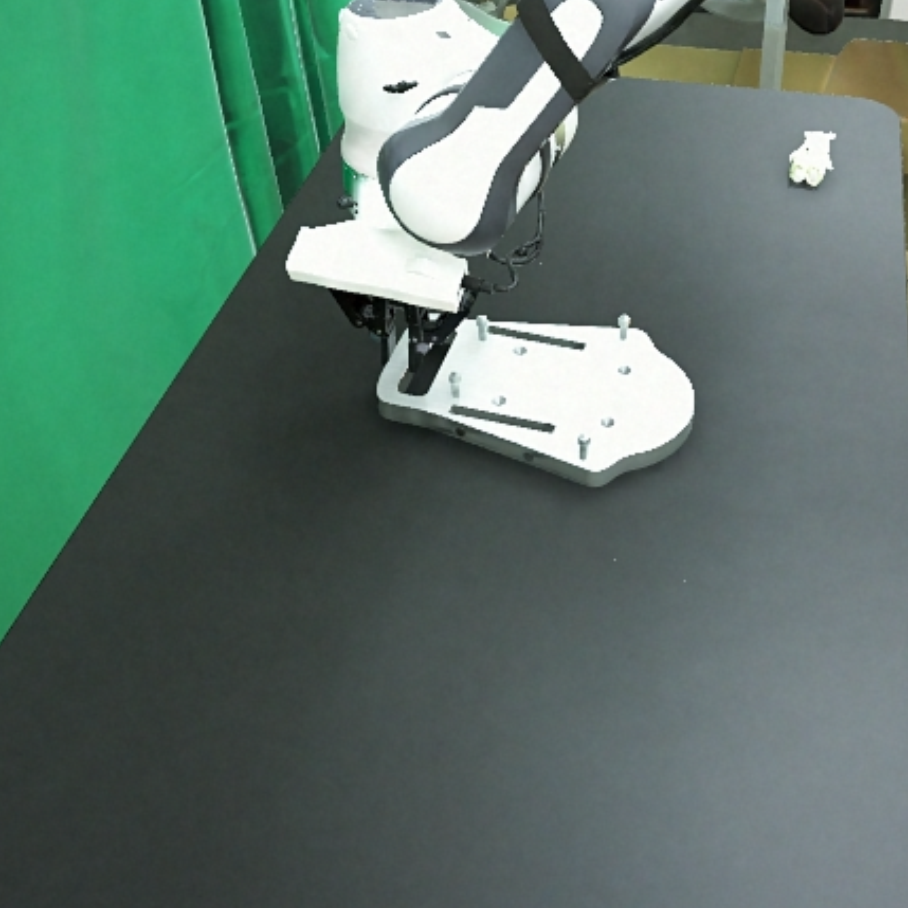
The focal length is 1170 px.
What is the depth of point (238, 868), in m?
0.748
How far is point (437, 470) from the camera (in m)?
1.009
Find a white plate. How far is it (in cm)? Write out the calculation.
Pixel: (570, 430)
Edges: (376, 401), (693, 401)
Span in pixels = 693 − 376 = 317 px
True span ≈ 28.0 cm
Distance from the camera = focal length × true span ÷ span in pixels = 1170 × 28.0 ÷ 317 = 103.3 cm
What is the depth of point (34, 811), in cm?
77.4
